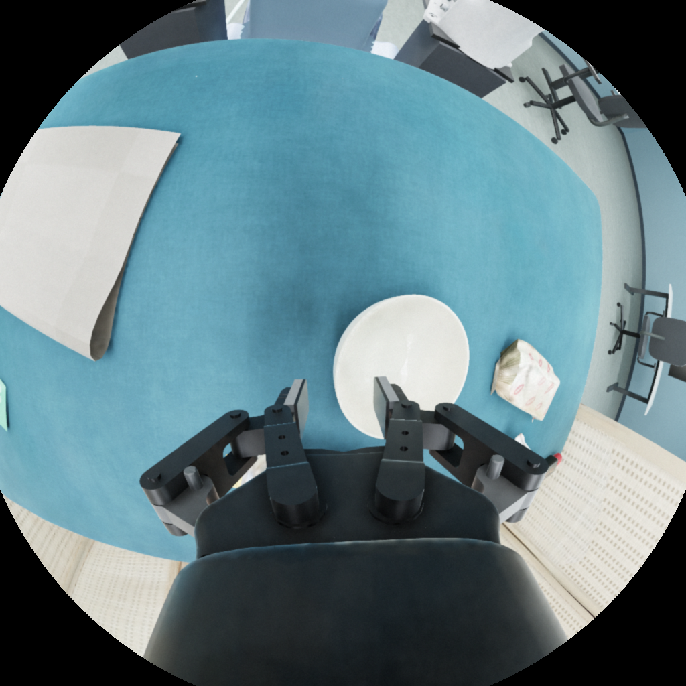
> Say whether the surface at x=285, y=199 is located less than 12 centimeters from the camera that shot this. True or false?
false
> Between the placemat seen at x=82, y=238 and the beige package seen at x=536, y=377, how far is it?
53.6 centimeters
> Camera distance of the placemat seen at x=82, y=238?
13.6 centimeters
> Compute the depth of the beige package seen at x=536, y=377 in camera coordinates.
27.0 centimeters
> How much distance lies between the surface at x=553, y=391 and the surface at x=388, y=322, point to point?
30.1 centimeters
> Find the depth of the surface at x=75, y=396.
16.7 centimeters
